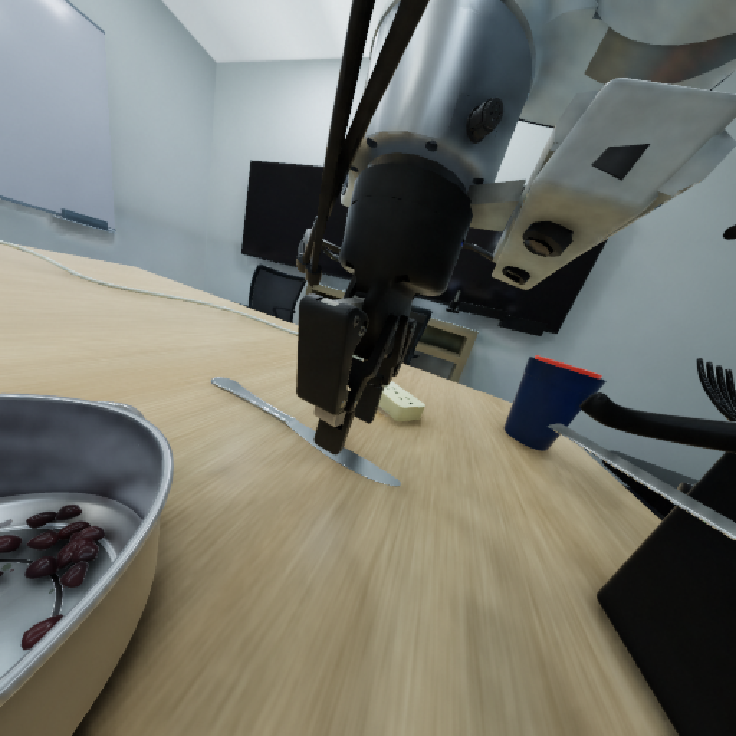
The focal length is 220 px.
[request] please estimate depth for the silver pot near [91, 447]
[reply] 98 mm
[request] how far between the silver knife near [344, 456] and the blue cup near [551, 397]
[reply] 279 mm
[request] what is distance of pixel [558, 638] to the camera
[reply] 108 mm
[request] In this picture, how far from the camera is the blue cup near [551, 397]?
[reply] 282 mm
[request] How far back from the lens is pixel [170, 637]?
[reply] 77 mm
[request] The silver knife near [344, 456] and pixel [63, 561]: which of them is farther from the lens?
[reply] the silver knife near [344, 456]
